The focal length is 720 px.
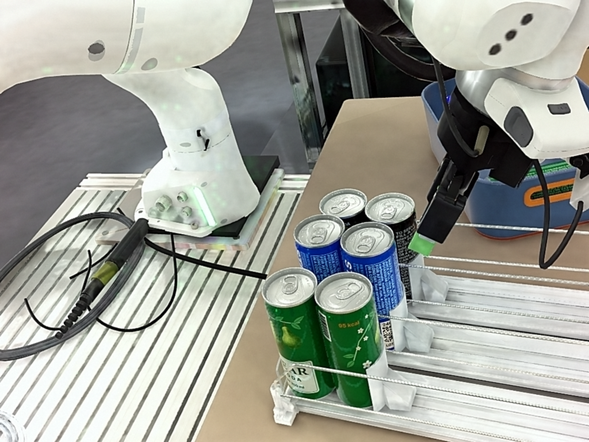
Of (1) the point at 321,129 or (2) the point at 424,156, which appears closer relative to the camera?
(2) the point at 424,156

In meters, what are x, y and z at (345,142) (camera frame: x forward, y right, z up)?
(1.115, 0.080, 0.122)

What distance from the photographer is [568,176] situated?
80.3 cm

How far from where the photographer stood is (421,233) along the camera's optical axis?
667 mm

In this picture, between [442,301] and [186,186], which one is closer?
[442,301]

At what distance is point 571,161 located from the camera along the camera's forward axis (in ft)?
2.04

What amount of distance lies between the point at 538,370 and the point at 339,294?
0.22m

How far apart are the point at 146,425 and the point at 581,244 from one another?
0.58 meters

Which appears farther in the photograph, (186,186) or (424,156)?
(186,186)

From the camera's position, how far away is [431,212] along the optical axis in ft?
2.09

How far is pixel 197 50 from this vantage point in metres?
0.39

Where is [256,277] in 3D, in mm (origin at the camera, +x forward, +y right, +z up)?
(1090, -57, -86)

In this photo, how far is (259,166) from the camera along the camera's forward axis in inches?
52.29

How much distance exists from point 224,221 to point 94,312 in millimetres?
255

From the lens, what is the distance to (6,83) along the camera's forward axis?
358 millimetres

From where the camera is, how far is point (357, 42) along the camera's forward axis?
86.25 inches

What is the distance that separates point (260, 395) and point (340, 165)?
430mm

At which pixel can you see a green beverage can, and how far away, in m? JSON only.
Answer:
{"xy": [357, 346], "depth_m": 0.634}
